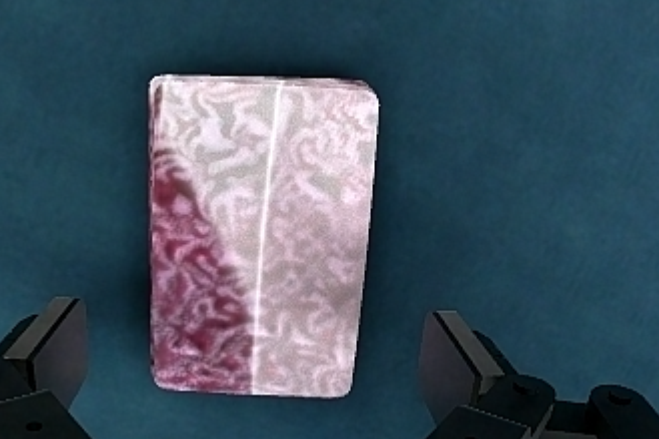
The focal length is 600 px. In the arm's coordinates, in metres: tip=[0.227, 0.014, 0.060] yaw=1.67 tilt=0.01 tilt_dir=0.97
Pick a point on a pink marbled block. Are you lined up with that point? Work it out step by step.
Pink marbled block: at (273, 301)
Going straight down, the gripper lands at: (255, 317)
Offset right in the picture ≈ 0.005 m
Offset up in the picture ≈ 0.004 m
Picture right, in the arm's axes = (cos(yaw), sin(yaw)) = (cos(1.67), sin(1.67)) = (-0.099, 0.995)
Picture up, in the arm's axes = (-sin(yaw), cos(yaw)) = (-0.995, -0.099)
Move = offset right · picture right + offset up · picture up = 0.005 · (-0.099, 0.995) + 0.004 · (-0.995, -0.099) = (-0.004, 0.005) m
Target = tip + move = (0.227, 0.014) + (-0.004, 0.005) = (0.223, 0.019) m
Distance to move = √((-0.004)² + 0.005²) = 0.006 m
Lined up (within 0.02 m)? 0.006 < 0.02, so yes
